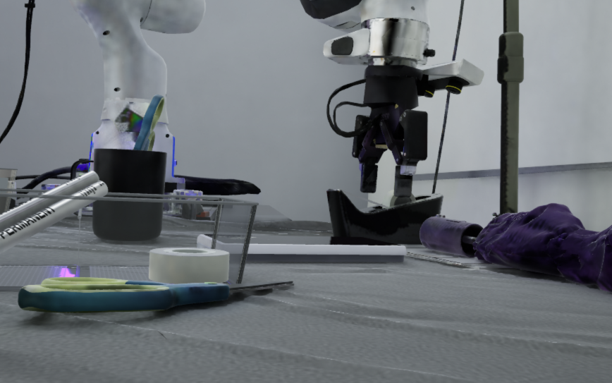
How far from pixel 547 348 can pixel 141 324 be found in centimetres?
20.1

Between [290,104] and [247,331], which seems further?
[290,104]

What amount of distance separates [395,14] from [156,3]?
542 mm

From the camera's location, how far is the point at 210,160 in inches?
110.09

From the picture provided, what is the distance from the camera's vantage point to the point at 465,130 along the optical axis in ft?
5.34

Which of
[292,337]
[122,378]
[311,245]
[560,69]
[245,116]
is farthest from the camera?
[245,116]

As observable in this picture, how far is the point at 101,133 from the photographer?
1.21 meters

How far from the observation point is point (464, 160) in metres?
1.62

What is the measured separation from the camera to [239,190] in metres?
1.49

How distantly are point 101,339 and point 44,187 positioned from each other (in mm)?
906

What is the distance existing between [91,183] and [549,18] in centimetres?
94.8

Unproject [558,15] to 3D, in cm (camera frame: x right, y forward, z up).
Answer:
(43.4, 117.0, 30.2)

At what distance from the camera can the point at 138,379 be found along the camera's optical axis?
0.812 feet

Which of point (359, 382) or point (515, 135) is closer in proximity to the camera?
point (359, 382)

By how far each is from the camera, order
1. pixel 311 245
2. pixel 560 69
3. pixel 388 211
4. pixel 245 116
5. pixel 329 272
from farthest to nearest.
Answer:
pixel 245 116 → pixel 560 69 → pixel 388 211 → pixel 311 245 → pixel 329 272

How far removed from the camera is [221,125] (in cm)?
279.9

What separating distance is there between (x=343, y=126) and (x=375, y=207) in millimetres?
1999

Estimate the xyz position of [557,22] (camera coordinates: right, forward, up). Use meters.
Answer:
(0.433, 1.174, 0.291)

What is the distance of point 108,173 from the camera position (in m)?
0.76

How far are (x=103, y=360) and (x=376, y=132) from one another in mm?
653

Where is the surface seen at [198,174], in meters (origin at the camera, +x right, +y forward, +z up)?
(-0.441, 2.792, 0.069)

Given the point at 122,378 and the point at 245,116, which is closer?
the point at 122,378

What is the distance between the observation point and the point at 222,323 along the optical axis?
13.95 inches
